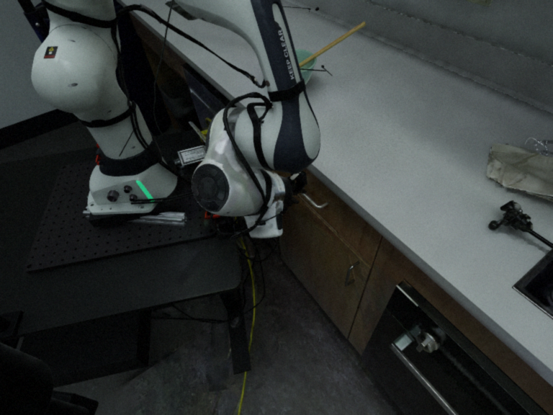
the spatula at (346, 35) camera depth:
86.9cm.
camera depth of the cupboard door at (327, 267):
104.7cm.
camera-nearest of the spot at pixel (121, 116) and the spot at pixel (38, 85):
The spot at pixel (38, 85).
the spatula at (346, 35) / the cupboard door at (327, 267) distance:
69.8cm.
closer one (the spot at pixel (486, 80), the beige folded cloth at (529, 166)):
The beige folded cloth at (529, 166).
